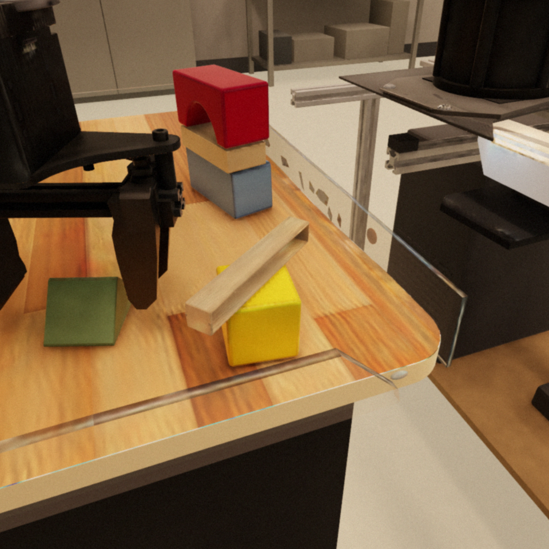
Prompt: Could you estimate how far the long rectangular block located at (225, 291) is from the camera (inches)? Leave out the unit.
Response: 6.0

Prompt: Can you tell how far the yellow cube located at (261, 319) is from the camera (inches)? Leave out the unit.
Response: 6.6

Prompt: What's the straight distance from the green triangular block located at (68, 309) over to the yellow cube located at (261, 319) (inches)? Leave out the unit.
Response: 3.3

